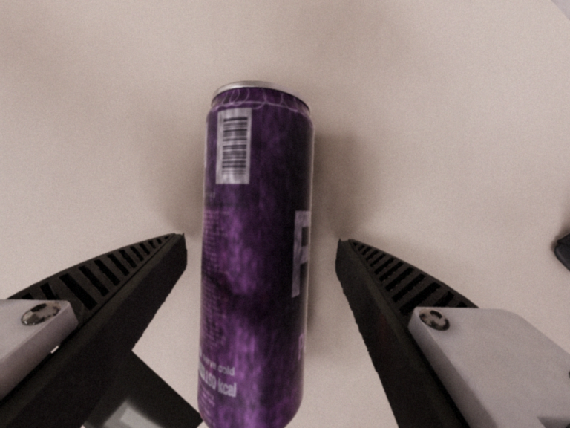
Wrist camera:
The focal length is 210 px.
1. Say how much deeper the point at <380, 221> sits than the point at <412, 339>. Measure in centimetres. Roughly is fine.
8
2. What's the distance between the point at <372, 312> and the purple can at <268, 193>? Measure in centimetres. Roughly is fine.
6
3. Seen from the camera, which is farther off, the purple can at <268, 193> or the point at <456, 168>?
point at <456, 168>
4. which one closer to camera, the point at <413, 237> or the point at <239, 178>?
point at <239, 178>
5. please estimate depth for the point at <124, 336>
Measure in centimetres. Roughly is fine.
7
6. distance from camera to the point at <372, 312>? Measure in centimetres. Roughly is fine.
8
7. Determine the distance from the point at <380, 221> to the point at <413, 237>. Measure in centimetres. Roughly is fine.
3
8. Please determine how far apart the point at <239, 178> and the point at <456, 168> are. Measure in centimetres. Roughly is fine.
15
